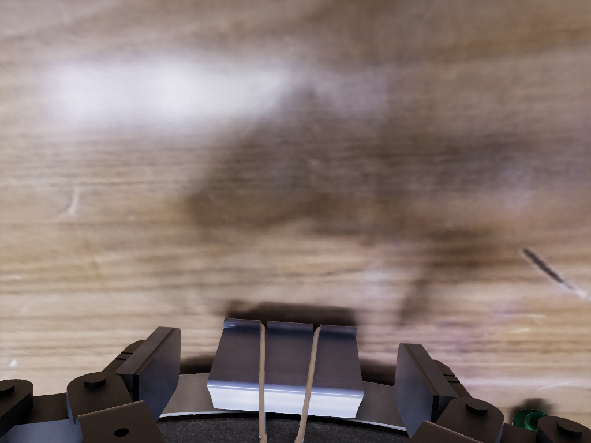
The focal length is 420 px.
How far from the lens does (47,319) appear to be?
6.66 inches

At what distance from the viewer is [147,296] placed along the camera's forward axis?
0.525 ft

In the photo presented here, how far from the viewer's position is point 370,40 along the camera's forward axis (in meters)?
0.108

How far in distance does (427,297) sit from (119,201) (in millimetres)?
114

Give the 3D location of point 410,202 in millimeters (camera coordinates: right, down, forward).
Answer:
(37, -6, 133)

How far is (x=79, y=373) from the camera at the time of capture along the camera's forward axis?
7.36 inches

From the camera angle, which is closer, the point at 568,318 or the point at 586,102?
the point at 586,102

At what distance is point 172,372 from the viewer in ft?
0.450

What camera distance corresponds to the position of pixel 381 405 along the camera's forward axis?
0.163 meters

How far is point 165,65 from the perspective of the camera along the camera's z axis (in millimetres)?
114

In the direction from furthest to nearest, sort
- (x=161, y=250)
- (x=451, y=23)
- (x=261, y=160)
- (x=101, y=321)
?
(x=101, y=321) > (x=161, y=250) > (x=261, y=160) > (x=451, y=23)

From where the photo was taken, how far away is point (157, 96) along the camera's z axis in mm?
118

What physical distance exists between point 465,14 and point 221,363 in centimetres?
12.7

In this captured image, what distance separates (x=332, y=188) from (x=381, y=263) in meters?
0.035

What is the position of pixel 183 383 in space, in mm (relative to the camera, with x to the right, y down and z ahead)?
(-45, 66, 170)

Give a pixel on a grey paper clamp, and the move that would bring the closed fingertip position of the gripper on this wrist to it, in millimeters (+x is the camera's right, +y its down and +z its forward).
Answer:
(241, 382), offset (-15, 4, -11)

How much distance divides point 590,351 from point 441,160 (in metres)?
0.108

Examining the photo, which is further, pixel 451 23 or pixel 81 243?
pixel 81 243
